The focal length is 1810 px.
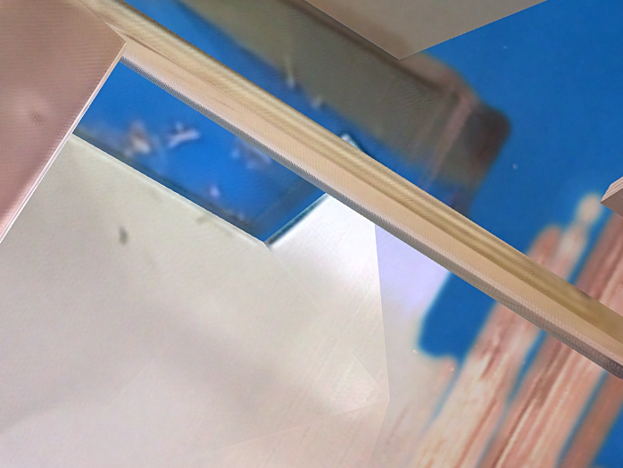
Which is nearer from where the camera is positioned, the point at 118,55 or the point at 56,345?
the point at 118,55

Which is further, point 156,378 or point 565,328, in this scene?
point 156,378

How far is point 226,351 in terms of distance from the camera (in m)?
1.833

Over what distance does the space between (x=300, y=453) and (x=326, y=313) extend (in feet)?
0.471

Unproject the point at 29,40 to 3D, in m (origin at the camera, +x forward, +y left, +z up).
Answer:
(1.291, 0.200, 0.137)

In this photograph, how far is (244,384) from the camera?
182.7cm

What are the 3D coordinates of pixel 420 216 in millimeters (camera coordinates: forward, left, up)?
(1290, -78, 12)

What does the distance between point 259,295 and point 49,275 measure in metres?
0.217

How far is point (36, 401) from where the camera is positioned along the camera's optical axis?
6.001 ft

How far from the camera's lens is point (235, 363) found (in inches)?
72.07

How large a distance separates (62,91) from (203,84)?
4.00 inches

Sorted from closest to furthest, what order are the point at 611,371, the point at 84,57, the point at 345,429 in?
the point at 84,57 → the point at 611,371 → the point at 345,429

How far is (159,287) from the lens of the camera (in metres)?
1.847

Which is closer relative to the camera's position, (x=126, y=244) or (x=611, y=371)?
(x=611, y=371)

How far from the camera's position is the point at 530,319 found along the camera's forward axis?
54.76 inches

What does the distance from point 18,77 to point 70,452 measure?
2.052ft

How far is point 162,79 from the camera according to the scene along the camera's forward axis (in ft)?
4.507

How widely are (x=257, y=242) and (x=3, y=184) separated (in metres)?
0.600

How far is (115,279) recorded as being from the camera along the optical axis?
1.851 m

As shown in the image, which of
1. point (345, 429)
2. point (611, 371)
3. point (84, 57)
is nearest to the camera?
point (84, 57)

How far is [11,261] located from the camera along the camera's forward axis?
6.108ft

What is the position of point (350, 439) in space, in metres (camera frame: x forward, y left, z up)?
(1.817, -0.039, -0.207)

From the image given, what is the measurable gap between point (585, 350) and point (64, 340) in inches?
25.75
